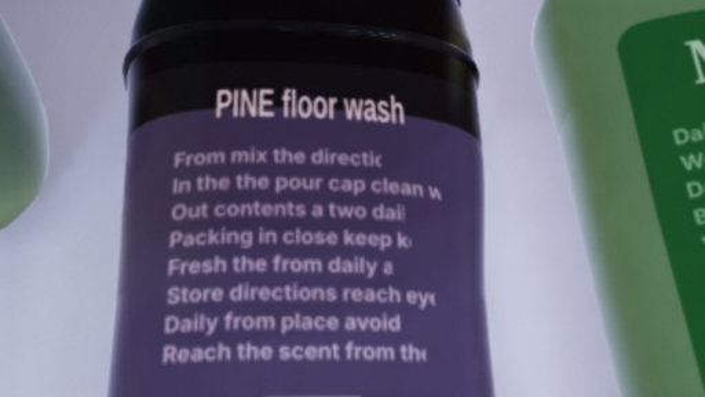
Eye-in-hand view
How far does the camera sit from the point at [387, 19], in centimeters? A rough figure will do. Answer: 16cm
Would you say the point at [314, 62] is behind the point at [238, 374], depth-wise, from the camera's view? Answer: yes
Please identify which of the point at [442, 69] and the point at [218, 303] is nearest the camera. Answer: the point at [218, 303]
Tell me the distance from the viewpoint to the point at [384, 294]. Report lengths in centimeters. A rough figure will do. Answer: 14cm
